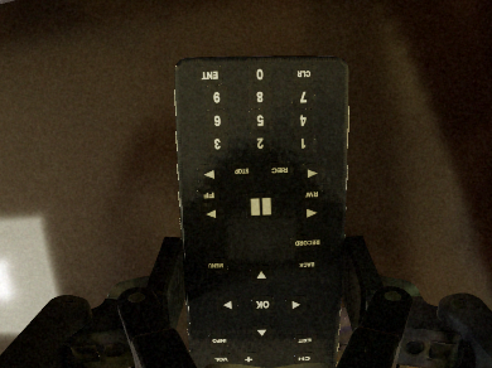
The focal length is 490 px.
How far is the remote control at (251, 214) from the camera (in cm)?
16.5
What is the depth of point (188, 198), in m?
0.162
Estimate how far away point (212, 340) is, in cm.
17.2
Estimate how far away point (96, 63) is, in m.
0.240
